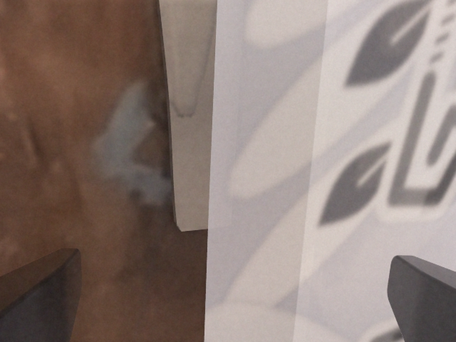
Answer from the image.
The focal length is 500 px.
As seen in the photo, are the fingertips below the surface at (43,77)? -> Yes.
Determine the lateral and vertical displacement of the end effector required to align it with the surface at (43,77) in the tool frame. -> Left 1.7 in / up 1.7 in.
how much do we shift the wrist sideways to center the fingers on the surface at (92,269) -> Left 1.4 in.
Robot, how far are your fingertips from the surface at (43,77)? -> 2.5 in.
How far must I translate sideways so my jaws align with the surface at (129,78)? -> Left 1.0 in.
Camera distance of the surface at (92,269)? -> 5.3 in.
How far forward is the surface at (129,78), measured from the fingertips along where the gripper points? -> 1.0 in.
